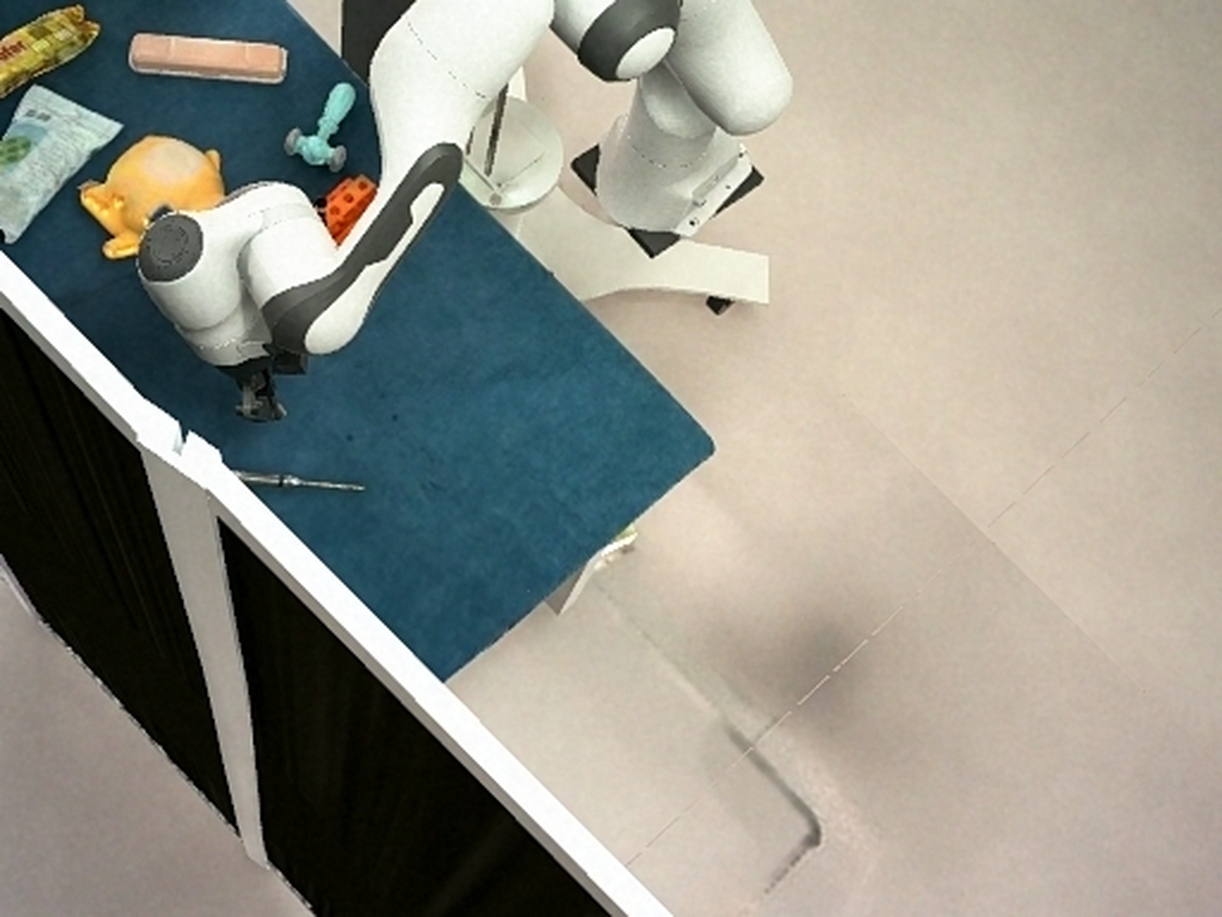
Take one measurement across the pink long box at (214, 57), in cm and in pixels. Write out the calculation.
Actual span ≈ 19.2 cm
Edge pixels: (131, 50), (283, 63)
Span in the image = sqrt((283 - 131)^2 + (63 - 50)^2) = 153 px
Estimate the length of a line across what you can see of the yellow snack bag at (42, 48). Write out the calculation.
Actual span ≈ 6.4 cm
Edge pixels: (29, 24), (52, 66)
Span in the image = sqrt((52 - 29)^2 + (66 - 24)^2) = 48 px
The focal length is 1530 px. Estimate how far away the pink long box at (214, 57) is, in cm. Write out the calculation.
Depth = focal length * actual span / span in the image = 1530 * 19.2 / 153 = 192.0 cm
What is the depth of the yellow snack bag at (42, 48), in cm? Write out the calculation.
Depth = focal length * actual span / span in the image = 1530 * 6.4 / 48 = 204.0 cm
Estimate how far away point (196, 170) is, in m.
1.862
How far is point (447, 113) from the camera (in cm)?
139.3
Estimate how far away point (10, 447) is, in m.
1.153
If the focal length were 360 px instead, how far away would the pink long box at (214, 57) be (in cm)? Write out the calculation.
Depth = focal length * actual span / span in the image = 360 * 19.2 / 153 = 45.2 cm
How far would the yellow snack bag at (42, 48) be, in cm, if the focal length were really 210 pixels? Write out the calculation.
Depth = focal length * actual span / span in the image = 210 * 6.4 / 48 = 28.0 cm
